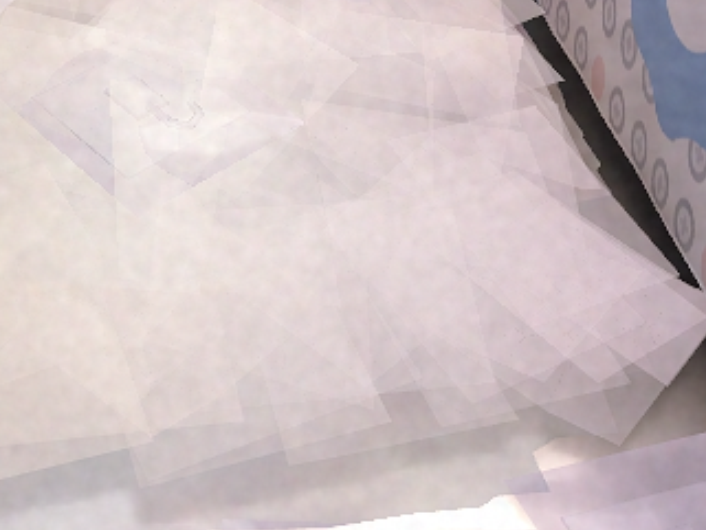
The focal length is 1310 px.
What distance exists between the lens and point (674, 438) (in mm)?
307

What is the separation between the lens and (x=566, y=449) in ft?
0.987

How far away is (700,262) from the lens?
341mm

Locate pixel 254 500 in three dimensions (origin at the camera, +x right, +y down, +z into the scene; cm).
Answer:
(-2.1, 5.0, 27.7)

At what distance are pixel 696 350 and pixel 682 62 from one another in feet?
0.246

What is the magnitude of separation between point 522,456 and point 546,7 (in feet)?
0.710

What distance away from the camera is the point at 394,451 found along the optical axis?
29.0 centimetres

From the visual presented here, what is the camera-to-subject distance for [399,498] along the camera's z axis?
0.282 metres

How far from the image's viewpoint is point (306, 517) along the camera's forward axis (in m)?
0.276

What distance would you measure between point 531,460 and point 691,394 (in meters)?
0.049

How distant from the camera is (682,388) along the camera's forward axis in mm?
322

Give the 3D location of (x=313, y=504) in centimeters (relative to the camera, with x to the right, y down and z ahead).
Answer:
(-0.8, 5.1, 27.8)

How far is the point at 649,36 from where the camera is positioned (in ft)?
1.211

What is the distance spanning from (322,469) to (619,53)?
0.176m

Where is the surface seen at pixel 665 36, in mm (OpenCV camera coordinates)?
(83, -61, 358)

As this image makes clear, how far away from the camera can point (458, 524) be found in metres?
0.279
